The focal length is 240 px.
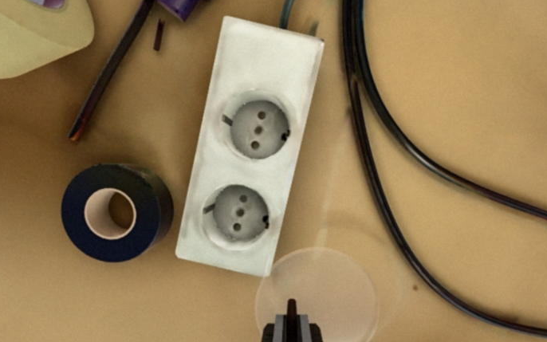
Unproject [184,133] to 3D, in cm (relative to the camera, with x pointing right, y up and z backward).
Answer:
(-6.4, 2.6, -18.3)

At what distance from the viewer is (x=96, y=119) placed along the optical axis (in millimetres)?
188

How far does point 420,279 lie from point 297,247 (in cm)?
9.8

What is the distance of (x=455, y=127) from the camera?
0.166 m

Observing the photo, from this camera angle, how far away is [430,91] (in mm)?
167

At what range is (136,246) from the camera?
0.166m

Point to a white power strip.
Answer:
(259, 60)

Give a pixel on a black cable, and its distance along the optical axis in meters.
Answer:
[533,210], 0.155 meters

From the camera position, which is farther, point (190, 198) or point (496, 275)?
point (496, 275)

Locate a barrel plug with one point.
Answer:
[293, 336]

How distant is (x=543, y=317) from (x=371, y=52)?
242mm

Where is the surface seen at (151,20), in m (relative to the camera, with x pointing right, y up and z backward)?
(-0.085, 0.106, -0.184)

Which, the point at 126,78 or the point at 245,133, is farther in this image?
the point at 126,78

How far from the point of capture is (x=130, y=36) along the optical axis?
0.179 meters

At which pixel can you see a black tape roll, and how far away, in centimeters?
(150, 193), 16.5 centimeters

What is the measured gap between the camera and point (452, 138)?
0.546 ft

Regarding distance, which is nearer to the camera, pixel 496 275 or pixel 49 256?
pixel 496 275

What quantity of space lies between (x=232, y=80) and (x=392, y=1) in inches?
5.20

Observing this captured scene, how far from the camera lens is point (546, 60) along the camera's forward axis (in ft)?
0.526

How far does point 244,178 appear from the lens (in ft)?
0.449

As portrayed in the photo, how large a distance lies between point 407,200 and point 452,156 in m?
0.046
